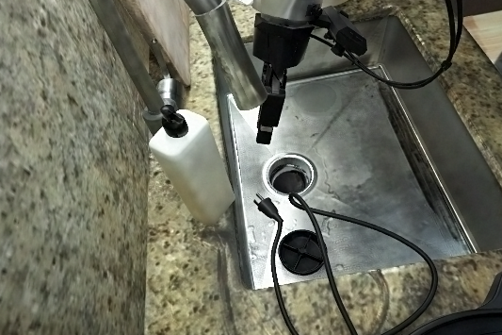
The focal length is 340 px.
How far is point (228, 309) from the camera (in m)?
0.436
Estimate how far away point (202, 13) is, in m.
0.247
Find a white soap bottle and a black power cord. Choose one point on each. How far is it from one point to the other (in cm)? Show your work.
White soap bottle: pixel (208, 192), depth ≈ 44.3 cm
Black power cord: pixel (273, 211), depth ≈ 50.0 cm
Offset in the image plane ≈ 9.3 cm
Depth offset = 50.0 - 44.3 = 5.7 cm
Straight-line distance = √(offset in the image plane² + depth offset²) = √(9.3² + 5.7²) = 10.9 cm
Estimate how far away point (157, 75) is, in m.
0.686
